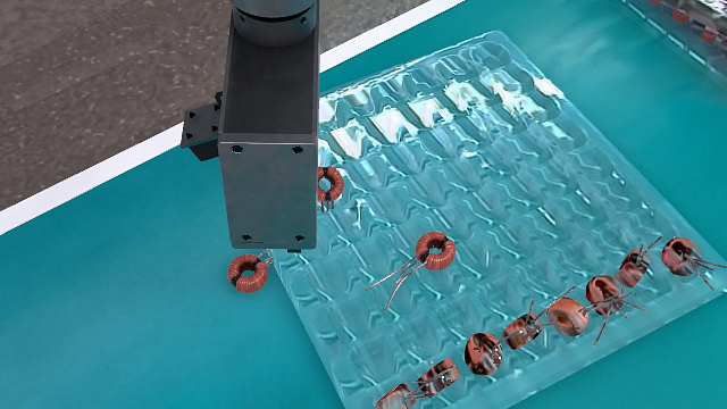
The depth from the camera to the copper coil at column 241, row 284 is 59.9 cm.
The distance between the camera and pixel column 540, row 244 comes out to 62.6 cm.
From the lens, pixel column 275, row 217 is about 43.3 cm away.
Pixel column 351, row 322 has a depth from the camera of 59.4 cm.
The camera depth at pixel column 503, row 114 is 71.0 cm.
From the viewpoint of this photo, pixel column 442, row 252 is 60.4 cm away.
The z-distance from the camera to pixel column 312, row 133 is 39.4 cm.
